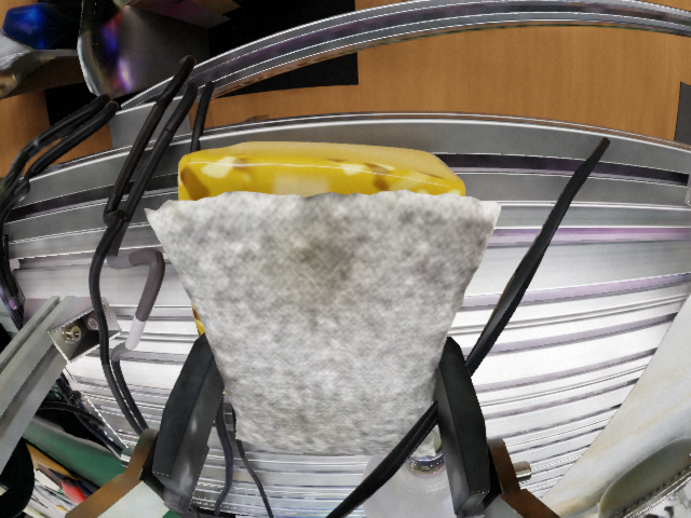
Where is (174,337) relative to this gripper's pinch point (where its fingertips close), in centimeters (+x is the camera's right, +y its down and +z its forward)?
(-10.3, 1.8, 8.1)

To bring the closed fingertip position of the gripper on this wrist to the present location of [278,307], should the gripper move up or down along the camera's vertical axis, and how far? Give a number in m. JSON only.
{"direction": "up", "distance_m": 0.019}

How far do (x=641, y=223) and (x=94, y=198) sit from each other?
327 mm

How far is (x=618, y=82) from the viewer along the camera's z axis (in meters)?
0.710

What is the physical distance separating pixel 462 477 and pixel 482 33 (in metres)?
0.940

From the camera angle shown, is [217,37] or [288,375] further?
[217,37]

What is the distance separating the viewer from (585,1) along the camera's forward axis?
0.426 ft

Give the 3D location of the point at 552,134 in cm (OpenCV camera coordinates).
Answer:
(9.6, -5.8, 13.2)

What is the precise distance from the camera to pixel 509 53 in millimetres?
711

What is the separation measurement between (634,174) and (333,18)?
194mm

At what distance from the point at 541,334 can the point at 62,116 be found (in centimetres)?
127.4

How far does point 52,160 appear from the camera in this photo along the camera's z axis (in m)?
0.146

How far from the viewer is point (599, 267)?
16.8cm

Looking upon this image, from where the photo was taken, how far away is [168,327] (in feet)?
0.623

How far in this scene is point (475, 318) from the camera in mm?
185

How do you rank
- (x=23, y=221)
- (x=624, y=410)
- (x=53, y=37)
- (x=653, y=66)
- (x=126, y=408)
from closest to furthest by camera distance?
(x=23, y=221), (x=126, y=408), (x=624, y=410), (x=53, y=37), (x=653, y=66)

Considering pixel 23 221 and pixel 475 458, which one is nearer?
pixel 475 458

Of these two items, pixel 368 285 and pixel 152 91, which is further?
pixel 152 91

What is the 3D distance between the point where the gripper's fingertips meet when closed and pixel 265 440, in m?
0.051

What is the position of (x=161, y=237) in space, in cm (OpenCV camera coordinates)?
(-4.7, -0.5, 7.9)

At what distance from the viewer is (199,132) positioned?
13.4 centimetres

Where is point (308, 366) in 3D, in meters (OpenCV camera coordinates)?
(-0.011, 0.032, 0.098)

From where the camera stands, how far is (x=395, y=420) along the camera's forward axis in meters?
0.109

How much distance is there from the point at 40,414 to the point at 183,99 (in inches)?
17.67

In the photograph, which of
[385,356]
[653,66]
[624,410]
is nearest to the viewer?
[385,356]

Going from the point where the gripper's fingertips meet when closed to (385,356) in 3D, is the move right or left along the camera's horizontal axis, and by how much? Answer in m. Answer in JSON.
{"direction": "right", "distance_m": 0.018}

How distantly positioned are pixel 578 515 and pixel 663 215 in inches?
30.61
